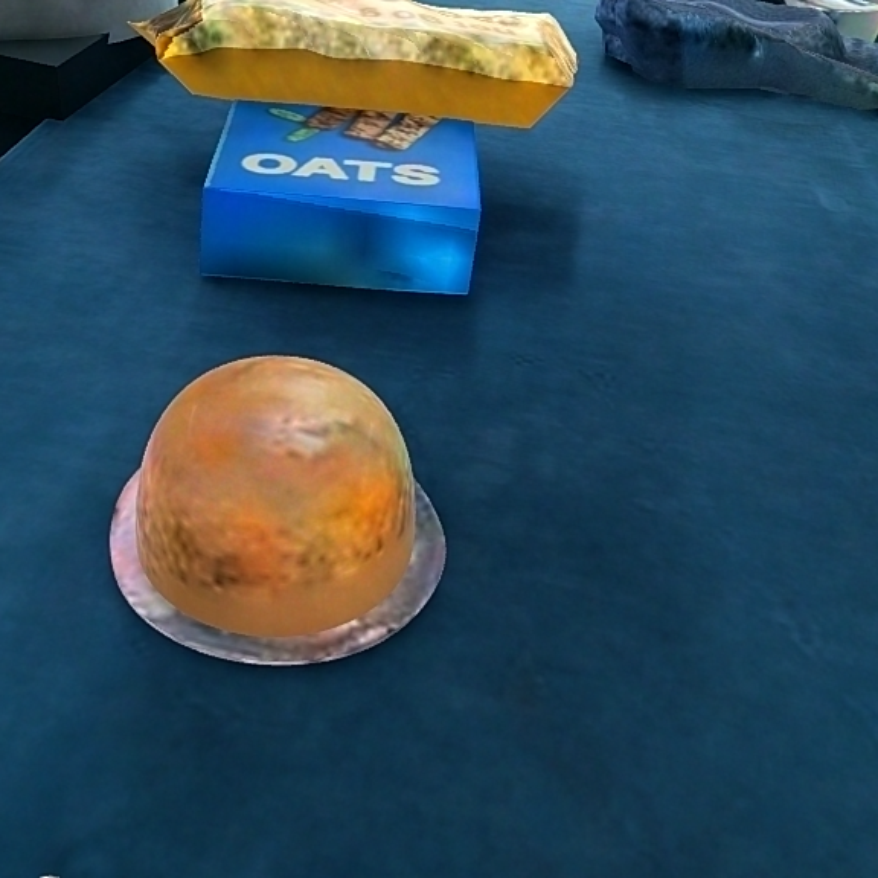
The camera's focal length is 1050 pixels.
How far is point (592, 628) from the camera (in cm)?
27.9
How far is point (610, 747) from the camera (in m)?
0.25
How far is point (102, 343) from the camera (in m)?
0.35
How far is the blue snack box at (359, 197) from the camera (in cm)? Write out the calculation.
Real size ≈ 9.8 cm
Edge pixels: (204, 185), (479, 207)
Apparent size = √((479 − 204)² + (207 − 185)²) = 276 px
Depth = focal length × real size / apparent size = 1050 × 9.8 / 276 = 37.3 cm
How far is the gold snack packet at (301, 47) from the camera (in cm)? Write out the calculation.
Real size ≈ 18.4 cm
Edge pixels: (138, 32), (574, 74)
Apparent size = √((574 − 138)² + (74 − 32)²) = 438 px
Depth = focal length × real size / apparent size = 1050 × 18.4 / 438 = 44.1 cm
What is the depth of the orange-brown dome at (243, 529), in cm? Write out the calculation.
Real size ≈ 8.2 cm
Edge pixels: (119, 584), (408, 457)
Apparent size = √((408 − 119)² + (584 − 457)²) = 316 px
Depth = focal length × real size / apparent size = 1050 × 8.2 / 316 = 27.2 cm
